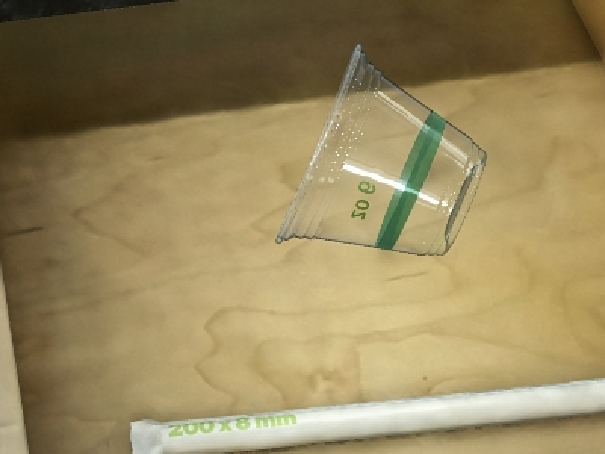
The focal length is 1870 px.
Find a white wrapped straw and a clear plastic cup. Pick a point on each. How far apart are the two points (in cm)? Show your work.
White wrapped straw: pixel (392, 418), depth ~ 79.4 cm
Clear plastic cup: pixel (398, 150), depth ~ 83.1 cm
Offset across the image ~ 11.5 cm
Depth offset = 83.1 - 79.4 = 3.7 cm
Straight-line distance = sqrt(offset across the image**2 + depth offset**2) = sqrt(11.5**2 + 3.7**2) = 12.1 cm
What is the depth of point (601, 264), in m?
0.882
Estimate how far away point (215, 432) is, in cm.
78.3
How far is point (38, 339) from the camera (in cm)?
83.4
